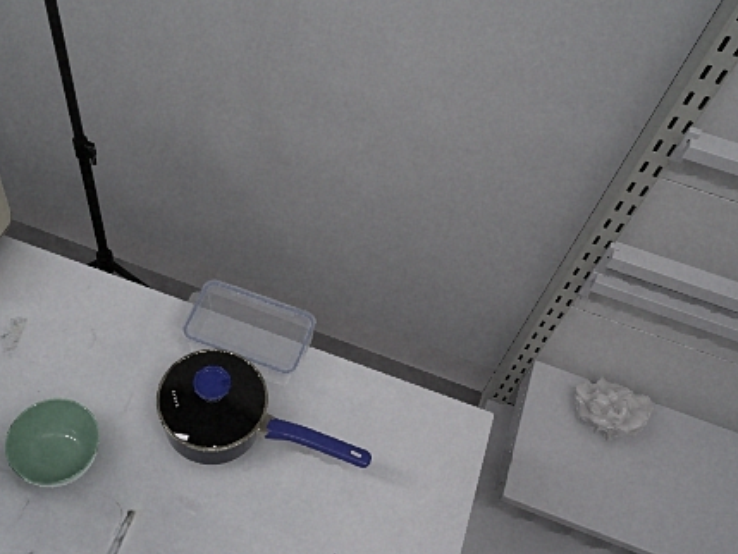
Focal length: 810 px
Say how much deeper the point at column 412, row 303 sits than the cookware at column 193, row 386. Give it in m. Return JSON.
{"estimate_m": 0.81}
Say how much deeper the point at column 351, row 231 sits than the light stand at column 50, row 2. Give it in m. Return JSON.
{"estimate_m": 0.66}
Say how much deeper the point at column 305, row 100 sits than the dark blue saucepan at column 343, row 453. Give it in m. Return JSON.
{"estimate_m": 0.42}
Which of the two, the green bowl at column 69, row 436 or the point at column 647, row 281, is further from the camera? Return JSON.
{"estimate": "point at column 647, row 281"}
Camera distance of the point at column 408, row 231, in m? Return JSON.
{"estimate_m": 1.77}
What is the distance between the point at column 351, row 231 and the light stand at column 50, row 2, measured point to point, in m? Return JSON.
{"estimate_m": 0.85}
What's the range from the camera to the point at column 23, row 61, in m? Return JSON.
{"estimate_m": 1.72}
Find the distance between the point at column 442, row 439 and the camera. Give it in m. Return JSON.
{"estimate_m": 1.28}
